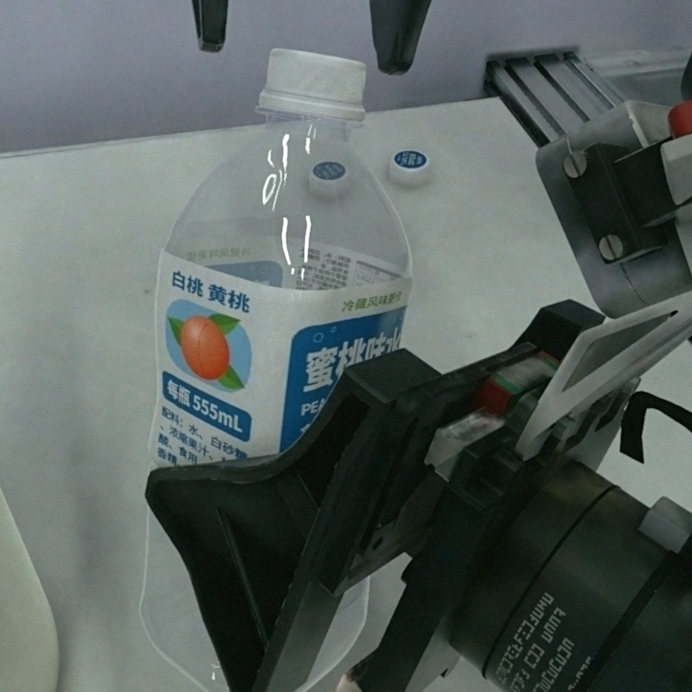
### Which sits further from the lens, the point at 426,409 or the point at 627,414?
point at 627,414

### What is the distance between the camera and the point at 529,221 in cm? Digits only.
55.3

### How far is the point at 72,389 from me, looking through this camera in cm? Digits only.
43.8

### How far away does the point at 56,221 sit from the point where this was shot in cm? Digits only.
54.6

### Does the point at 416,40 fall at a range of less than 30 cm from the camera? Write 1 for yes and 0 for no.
1

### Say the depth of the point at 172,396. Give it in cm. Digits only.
22.9

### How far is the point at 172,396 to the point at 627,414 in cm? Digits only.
12.8

